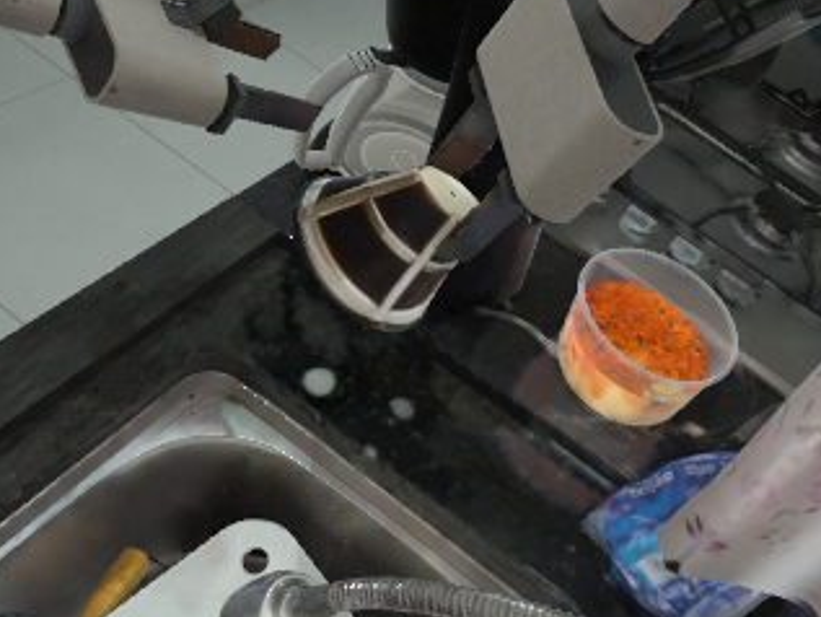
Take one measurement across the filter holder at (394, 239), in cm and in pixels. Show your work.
True size ≈ 11.7 cm
Edges: (303, 184), (445, 274)
Apparent size = sqrt((445 - 303)^2 + (274 - 184)^2) = 168 px
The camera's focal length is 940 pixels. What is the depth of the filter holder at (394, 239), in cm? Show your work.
Distance from the camera = focal length * true size / apparent size = 940 * 11.7 / 168 = 65.5 cm
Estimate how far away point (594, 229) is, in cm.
103.9
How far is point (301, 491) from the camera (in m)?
0.792
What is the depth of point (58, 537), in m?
0.696
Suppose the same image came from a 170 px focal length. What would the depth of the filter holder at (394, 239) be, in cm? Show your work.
Distance from the camera = focal length * true size / apparent size = 170 * 11.7 / 168 = 11.8 cm
